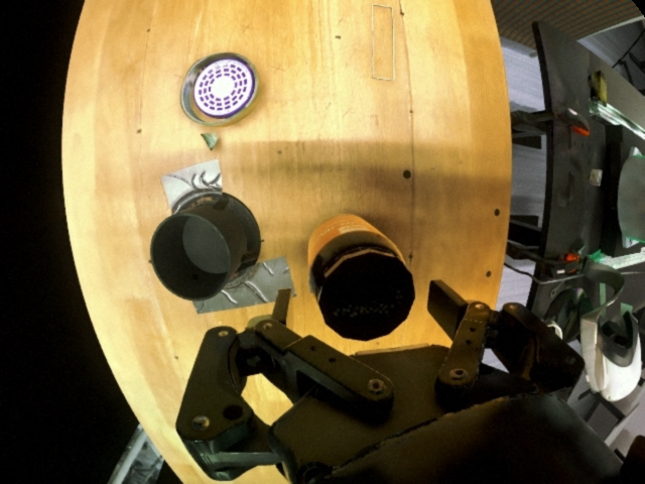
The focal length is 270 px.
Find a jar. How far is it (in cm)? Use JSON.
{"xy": [347, 264], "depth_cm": 16.1}
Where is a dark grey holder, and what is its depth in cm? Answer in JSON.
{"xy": [205, 265], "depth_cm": 27.7}
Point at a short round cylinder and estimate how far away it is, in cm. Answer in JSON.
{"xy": [258, 94], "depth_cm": 22.8}
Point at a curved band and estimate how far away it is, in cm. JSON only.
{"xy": [607, 352], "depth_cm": 22.7}
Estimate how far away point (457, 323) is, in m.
0.123
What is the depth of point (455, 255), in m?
0.296
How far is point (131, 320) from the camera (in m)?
0.294
